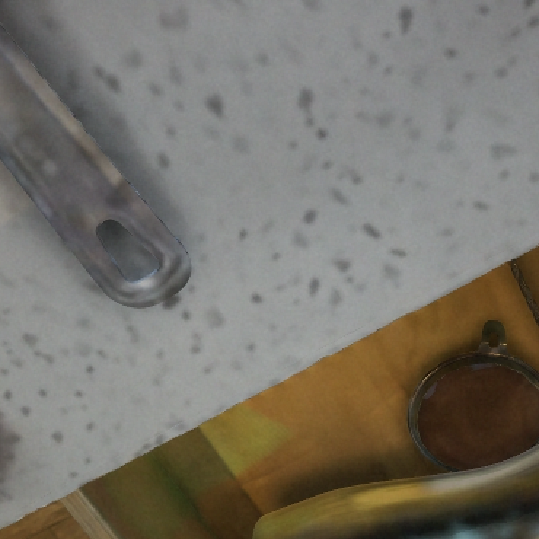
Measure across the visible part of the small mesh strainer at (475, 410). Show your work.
Physical size ≈ 7.5 cm
Edges: (421, 451), (533, 368)
Size in pixels = √((533 − 421)² + (451 − 368)²) = 139 px
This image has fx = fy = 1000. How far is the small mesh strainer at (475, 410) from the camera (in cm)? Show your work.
Distance = focal length × physical size ÷ size in pixels = 1000 × 7.5 ÷ 139 = 54.0 cm
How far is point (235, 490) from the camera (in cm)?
57.2
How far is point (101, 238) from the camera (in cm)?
19.2
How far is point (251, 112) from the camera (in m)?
0.18
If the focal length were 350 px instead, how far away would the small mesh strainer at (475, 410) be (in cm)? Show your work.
Distance = focal length × physical size ÷ size in pixels = 350 × 7.5 ÷ 139 = 18.9 cm
